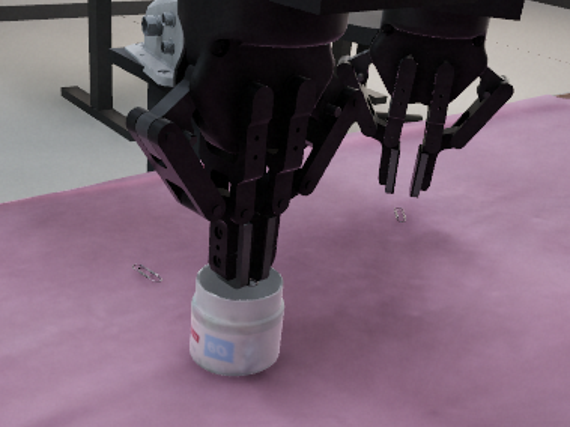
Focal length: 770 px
What's the z-distance of the spot at (176, 339) from the camera in centimetres? A rough figure will do.
=> 43cm
Distance from camera: which is greater, the spot at (259, 205) or the spot at (291, 232)?
=> The spot at (291, 232)
Identify whichever of the spot at (303, 346) and the spot at (533, 298) lies farther from the camera.
=> The spot at (533, 298)
Depth reading at the spot at (384, 179) in centimetres? A rough figure will do.
=> 61cm
Tell me the distance from the camera to the spot at (304, 281). (Unit: centimetres) A rough figure will do.
=> 50cm
